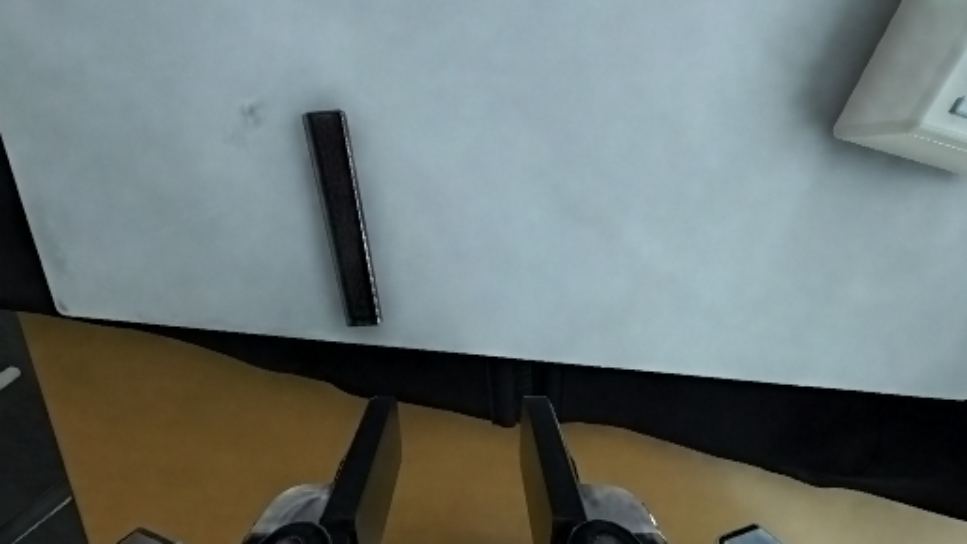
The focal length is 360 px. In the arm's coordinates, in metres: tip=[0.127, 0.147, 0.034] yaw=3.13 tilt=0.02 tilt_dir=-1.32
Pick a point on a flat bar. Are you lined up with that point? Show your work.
Flat bar: at (359, 304)
Spot straight below the gripper: (464, 363)
Error right in the image ≈ -0.029 m
Error up in the image ≈ 0.030 m
Image right, in the arm's axes = (cos(yaw), sin(yaw)) = (cos(3.13), sin(3.13)) = (-1.000, 0.012)
Image up, in the arm's axes = (-sin(yaw), cos(yaw)) = (-0.012, -1.000)
Move = error right × image right + error up × image up = -0.029 × (-1.000, 0.012) + 0.030 × (-0.012, -1.000) = (0.029, -0.030) m
Target = tip + move = (0.127, 0.147) + (0.029, -0.030) = (0.156, 0.117) m
Length of the move = √(0.029² + (-0.030)²) = 0.042 m
Lined up (within 0.02 m)? 0.042 ≥ 0.02, so no
